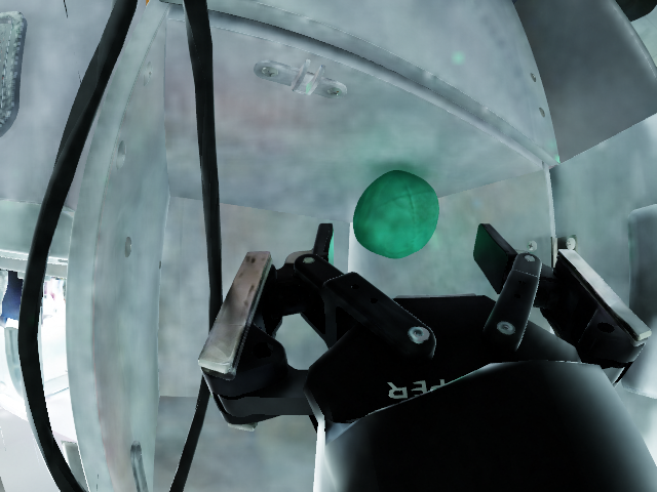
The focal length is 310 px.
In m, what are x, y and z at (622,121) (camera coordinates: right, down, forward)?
(0.237, -0.101, 0.157)

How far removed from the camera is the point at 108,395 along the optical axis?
0.247ft

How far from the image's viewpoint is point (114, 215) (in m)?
0.083

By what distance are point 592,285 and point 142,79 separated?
17.4 centimetres

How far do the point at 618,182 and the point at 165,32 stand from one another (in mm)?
235

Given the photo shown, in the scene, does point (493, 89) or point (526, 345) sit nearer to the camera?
point (526, 345)

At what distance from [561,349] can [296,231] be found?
1.128 ft

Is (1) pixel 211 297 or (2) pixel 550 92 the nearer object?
(1) pixel 211 297

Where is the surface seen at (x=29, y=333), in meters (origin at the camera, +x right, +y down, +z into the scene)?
(-0.061, 0.018, 0.041)

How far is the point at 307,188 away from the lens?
28.2 centimetres

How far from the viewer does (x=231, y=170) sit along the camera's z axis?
242mm

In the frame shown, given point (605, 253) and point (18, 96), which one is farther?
point (605, 253)

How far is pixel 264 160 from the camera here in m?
0.219

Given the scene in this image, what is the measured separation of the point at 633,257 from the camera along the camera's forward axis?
92 mm

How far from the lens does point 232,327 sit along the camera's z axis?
0.082 m

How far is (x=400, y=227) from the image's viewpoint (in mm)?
202

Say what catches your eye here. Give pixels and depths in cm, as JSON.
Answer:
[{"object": "green toy", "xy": [384, 217], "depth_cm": 20.1}]

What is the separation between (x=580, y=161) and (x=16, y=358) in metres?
0.555
